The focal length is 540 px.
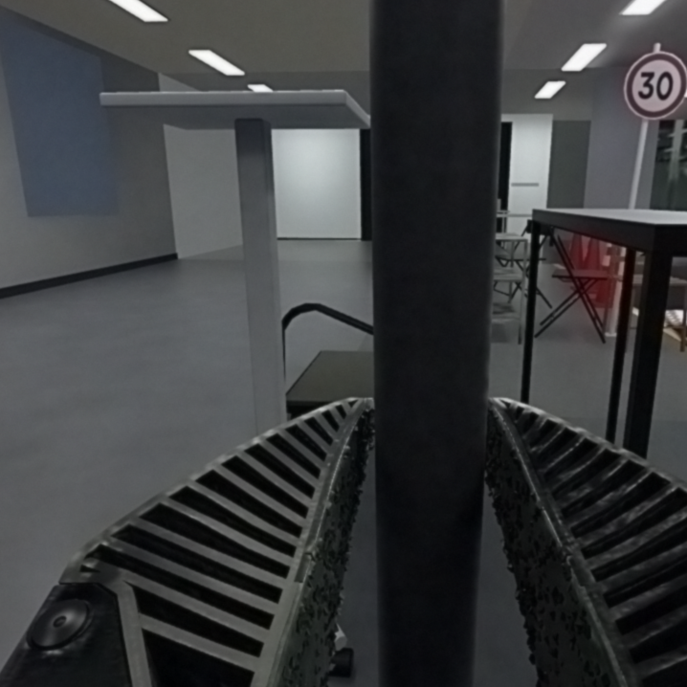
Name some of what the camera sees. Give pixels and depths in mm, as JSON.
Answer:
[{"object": "dark grey pole", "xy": [417, 181], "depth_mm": 68}]

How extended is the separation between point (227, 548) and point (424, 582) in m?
0.034

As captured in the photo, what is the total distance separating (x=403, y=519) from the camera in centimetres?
8.2

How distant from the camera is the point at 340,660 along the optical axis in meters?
1.089

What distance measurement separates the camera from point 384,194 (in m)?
0.071

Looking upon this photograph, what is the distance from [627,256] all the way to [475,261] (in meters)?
1.855

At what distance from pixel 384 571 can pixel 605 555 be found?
1.60 inches

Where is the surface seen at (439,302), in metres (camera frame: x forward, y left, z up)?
(0.071, -0.013, 0.006)

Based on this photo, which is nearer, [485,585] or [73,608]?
[73,608]

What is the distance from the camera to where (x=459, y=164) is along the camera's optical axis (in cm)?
6.6

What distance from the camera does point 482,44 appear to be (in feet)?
0.209

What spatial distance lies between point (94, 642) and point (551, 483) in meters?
0.056

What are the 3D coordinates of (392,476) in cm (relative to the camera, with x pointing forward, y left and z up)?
(8.2, -0.8, -2.0)

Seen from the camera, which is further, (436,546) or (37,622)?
(436,546)

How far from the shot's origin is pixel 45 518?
1.751 m

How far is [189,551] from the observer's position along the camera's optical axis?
65 mm

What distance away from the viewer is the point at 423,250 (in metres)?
0.070

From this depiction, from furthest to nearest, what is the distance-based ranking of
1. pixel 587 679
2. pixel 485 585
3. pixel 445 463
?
1. pixel 485 585
2. pixel 445 463
3. pixel 587 679
